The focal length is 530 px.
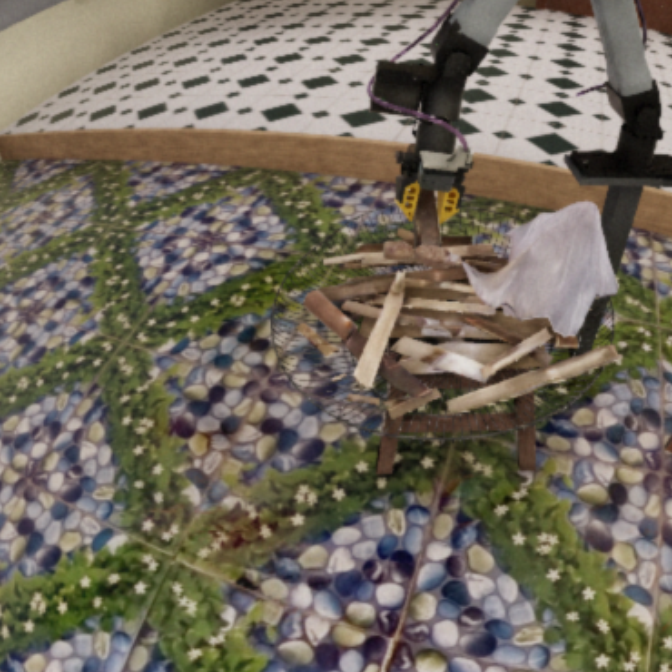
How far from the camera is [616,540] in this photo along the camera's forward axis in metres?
0.760

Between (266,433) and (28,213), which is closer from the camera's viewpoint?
(266,433)

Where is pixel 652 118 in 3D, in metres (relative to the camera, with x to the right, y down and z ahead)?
(0.439, -0.320, 0.611)

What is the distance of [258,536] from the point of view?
869 mm

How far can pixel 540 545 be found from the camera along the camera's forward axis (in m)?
0.783

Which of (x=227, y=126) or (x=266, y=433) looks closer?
(x=266, y=433)

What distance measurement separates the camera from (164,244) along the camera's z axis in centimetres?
150.7

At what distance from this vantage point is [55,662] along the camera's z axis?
730 millimetres

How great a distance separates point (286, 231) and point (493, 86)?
102.8 cm

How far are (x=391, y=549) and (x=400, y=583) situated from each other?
6.3cm

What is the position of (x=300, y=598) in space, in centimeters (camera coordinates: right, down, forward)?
(-7.1, 42.2, 78.4)

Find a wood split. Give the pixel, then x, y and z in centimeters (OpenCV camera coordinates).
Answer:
[491, 393], at (20.2, 7.5, 66.5)

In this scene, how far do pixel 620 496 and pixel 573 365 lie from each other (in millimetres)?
358

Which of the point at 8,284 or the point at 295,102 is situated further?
the point at 295,102

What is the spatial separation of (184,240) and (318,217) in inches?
15.87

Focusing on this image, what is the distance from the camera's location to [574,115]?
1.583 m

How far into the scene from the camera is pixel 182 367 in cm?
116.1

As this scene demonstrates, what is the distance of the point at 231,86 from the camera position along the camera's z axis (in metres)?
2.033

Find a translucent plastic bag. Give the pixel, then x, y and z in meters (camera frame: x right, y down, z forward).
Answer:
[545,260], at (0.295, -0.109, 0.700)
